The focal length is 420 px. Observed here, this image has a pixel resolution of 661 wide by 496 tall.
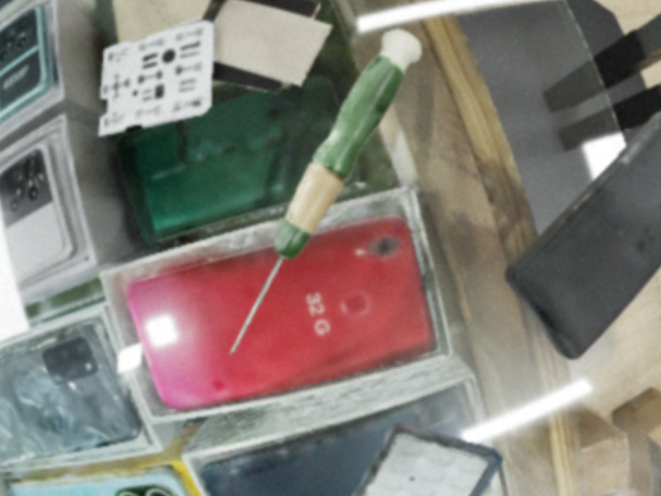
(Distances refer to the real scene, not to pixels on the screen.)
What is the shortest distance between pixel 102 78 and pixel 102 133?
0.025m

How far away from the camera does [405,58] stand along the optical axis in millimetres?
133

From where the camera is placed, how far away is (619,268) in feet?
0.441

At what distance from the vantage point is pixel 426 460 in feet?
0.475

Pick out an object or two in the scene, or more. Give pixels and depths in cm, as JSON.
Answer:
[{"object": "dark grey slab", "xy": [637, 212], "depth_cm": 13.4}, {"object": "white sheet", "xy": [151, 82], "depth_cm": 14.4}, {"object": "green screwdriver", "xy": [361, 104], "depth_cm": 13.1}, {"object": "small grey plate", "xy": [275, 35], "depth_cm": 14.2}]

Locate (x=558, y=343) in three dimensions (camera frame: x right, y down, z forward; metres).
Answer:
(0.086, 0.036, 0.138)

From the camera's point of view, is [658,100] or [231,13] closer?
[231,13]

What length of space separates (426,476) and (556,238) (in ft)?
0.343

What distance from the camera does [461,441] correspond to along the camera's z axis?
0.146 meters

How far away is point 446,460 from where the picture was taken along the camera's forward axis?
0.145 m

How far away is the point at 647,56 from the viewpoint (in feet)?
1.515

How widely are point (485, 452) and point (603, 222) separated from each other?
101mm

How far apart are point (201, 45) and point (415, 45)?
79 mm

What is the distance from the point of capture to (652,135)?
0.434 ft

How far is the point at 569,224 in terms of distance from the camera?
0.135 meters

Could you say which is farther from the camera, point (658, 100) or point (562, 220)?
point (658, 100)

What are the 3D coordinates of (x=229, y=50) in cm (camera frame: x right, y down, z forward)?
(-3.9, -7.4, 14.3)
